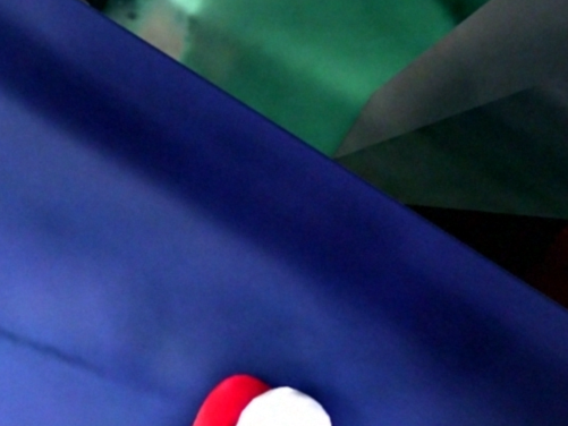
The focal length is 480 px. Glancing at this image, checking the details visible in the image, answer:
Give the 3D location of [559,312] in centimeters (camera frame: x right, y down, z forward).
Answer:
(8.2, 2.9, 15.1)

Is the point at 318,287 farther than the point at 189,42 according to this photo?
No

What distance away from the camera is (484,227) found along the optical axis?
0.650m

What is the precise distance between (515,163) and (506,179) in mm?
47

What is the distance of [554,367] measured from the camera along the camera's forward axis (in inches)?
5.97

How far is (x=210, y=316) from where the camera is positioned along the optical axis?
0.470 feet

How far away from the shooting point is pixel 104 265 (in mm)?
140

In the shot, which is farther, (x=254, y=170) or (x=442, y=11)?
(x=442, y=11)

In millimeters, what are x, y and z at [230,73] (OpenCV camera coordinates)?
(-94, -247, 820)

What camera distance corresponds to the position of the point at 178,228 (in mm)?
141

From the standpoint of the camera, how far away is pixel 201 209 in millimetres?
142

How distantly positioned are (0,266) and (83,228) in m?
0.028

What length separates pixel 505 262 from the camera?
0.550 meters

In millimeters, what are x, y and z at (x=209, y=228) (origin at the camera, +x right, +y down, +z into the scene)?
(-23, 5, 142)

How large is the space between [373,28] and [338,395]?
79.7 cm

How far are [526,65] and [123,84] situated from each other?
0.222 meters

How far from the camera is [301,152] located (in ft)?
0.469

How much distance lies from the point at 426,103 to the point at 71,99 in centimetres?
34.6

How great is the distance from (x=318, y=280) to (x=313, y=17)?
77.3 centimetres

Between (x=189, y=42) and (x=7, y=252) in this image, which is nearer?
(x=7, y=252)

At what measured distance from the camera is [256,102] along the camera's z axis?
826mm
